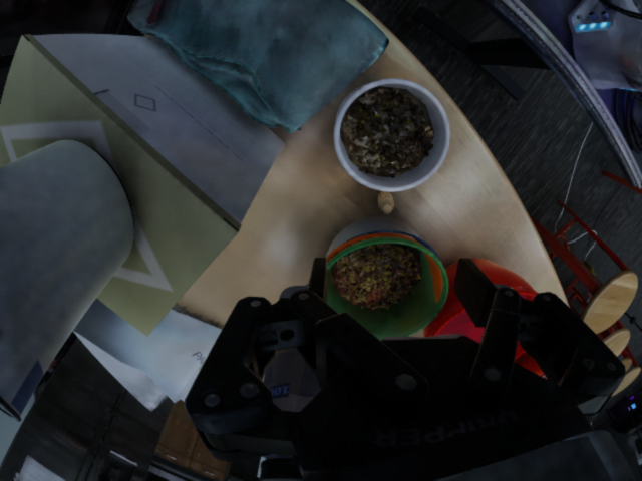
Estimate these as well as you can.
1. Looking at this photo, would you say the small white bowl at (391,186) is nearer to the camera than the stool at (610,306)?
yes
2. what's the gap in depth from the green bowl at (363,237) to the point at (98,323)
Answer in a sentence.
I'd say 45 millimeters.
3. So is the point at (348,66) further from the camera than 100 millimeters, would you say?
yes
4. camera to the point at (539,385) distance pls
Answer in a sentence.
I'd say 64 millimeters.
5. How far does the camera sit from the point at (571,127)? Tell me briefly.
1029 millimeters or so.
